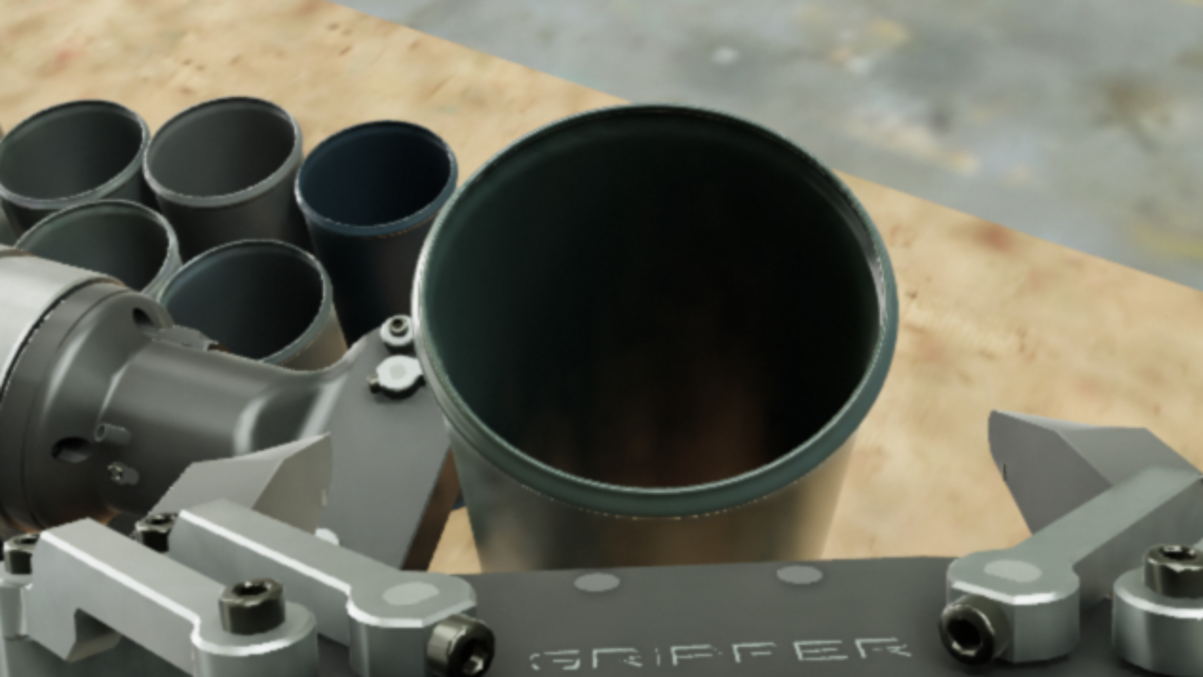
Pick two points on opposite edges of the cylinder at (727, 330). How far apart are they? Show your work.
Real size ≈ 8.5 cm
Edges: (414, 343), (898, 324)
Size in pixels = √((898 - 414)² + (343 - 324)²) = 484 px
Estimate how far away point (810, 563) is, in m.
0.14
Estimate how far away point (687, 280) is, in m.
0.33
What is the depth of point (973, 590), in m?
0.12
